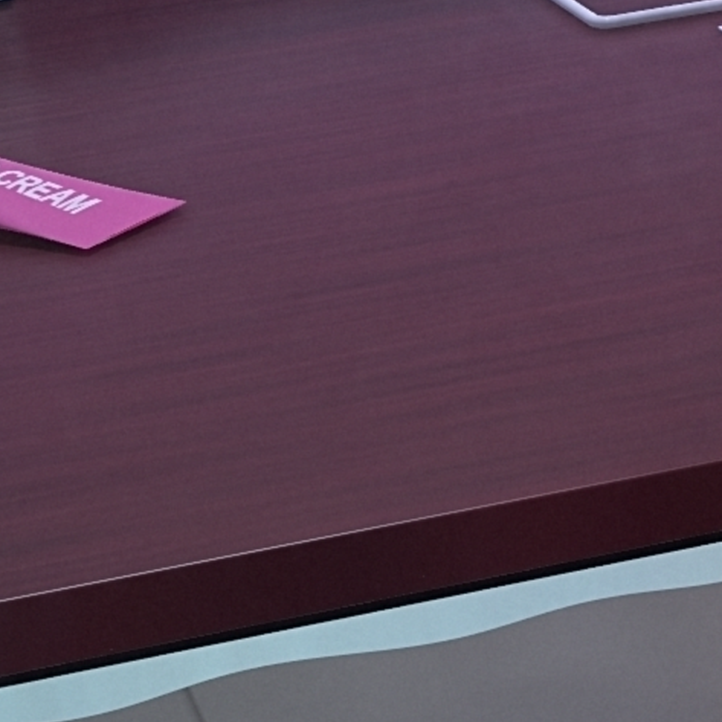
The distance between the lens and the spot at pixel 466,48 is 39.6 inches.
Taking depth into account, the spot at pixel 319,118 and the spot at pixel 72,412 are 10.2 inches apart.
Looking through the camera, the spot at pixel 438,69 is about 38.7 inches away.
